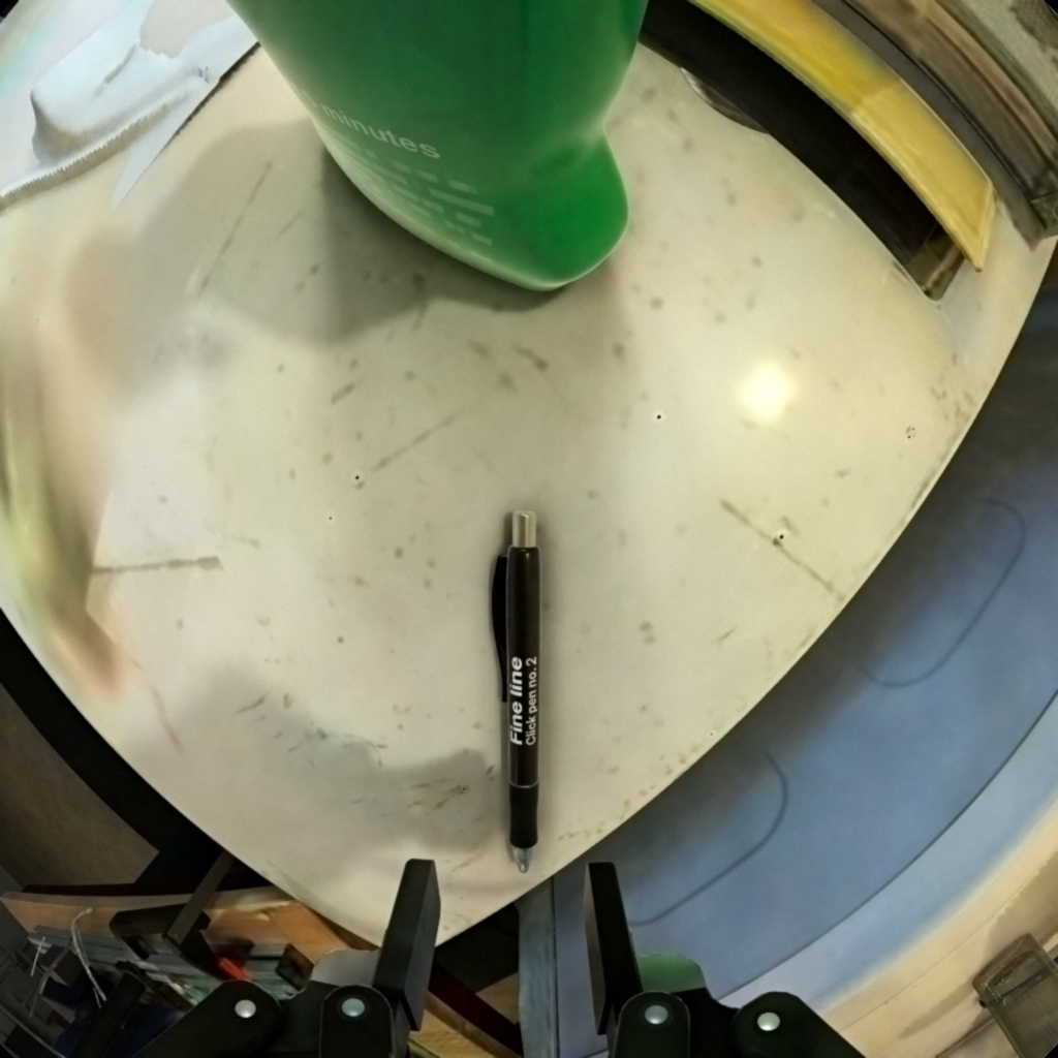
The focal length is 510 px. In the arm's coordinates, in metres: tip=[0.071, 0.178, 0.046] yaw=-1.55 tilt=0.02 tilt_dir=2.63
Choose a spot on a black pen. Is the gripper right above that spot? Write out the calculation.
Black pen: at (523, 647)
Where the gripper would land: (518, 746)
Offset right in the image: about 0.002 m
Offset up in the image: about 0.038 m
Image right, in the arm's axes = (cos(yaw), sin(yaw)) = (cos(-1.55), sin(-1.55)) = (0.021, -1.000)
Image up, in the arm's axes = (-sin(yaw), cos(yaw)) = (1.000, 0.021)
Move = offset right * image right + offset up * image up = 0.002 * (0.021, -1.000) + 0.038 * (1.000, 0.021) = (0.038, -0.001) m
Target = tip + move = (0.071, 0.178) + (0.038, -0.001) = (0.109, 0.177) m
Length of the move = sqrt(0.038^2 + (-0.001)^2) = 0.038 m
Lined up (within 0.02 m)? 0.038 >= 0.02, so no
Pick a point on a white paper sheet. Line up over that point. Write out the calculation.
White paper sheet: at (136, 118)
Where the gripper would land: (518, 746)
Offset right in the image: about -0.177 m
Offset up in the image: about 0.265 m
Image right, in the arm's axes = (cos(yaw), sin(yaw)) = (cos(-1.55), sin(-1.55)) = (0.021, -1.000)
Image up, in the arm's axes = (-sin(yaw), cos(yaw)) = (1.000, 0.021)
Move = offset right * image right + offset up * image up = -0.177 * (0.021, -1.000) + 0.265 * (1.000, 0.021) = (0.261, 0.183) m
Target = tip + move = (0.071, 0.178) + (0.261, 0.183) = (0.332, 0.361) m
Length of the move = sqrt(0.261^2 + 0.183^2) = 0.319 m
Already lined up (within 0.02 m)? 0.319 >= 0.02, so no
